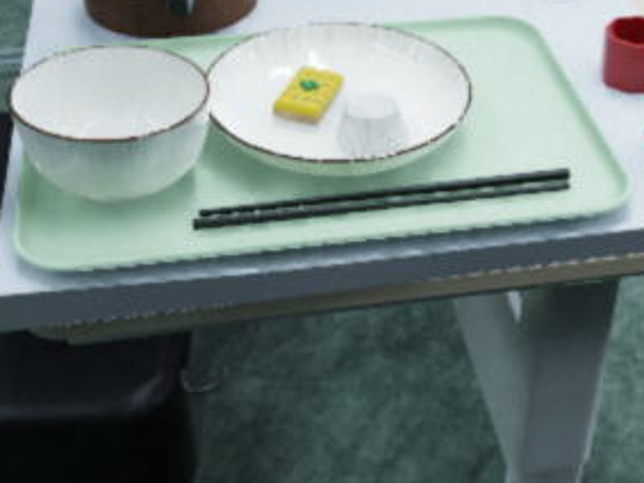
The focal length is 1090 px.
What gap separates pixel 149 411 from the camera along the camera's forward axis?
1.109m

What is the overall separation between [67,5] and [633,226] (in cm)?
50.5

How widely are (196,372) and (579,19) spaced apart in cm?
58.8

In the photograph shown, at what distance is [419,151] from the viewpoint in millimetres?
684

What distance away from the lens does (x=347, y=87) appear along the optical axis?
30.85 inches

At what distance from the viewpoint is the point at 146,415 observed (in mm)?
1108

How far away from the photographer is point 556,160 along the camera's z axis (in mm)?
720

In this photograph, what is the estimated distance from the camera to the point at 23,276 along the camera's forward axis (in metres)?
0.645

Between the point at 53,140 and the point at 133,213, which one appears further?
the point at 133,213

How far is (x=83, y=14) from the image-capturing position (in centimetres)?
90.6

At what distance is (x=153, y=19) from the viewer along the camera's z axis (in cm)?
85.8

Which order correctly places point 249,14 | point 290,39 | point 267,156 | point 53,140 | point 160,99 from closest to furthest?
point 53,140 < point 267,156 < point 160,99 < point 290,39 < point 249,14

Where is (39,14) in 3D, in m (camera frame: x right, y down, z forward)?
(-0.223, -0.181, 0.907)

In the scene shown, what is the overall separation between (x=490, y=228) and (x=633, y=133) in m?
0.156

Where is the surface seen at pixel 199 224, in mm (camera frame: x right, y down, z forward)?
(-72, -10, 663)

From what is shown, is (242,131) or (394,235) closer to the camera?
(394,235)

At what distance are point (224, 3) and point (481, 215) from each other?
0.311m

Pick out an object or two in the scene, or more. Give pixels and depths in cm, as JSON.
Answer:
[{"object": "white bowl", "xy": [151, 117], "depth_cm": 73.1}]
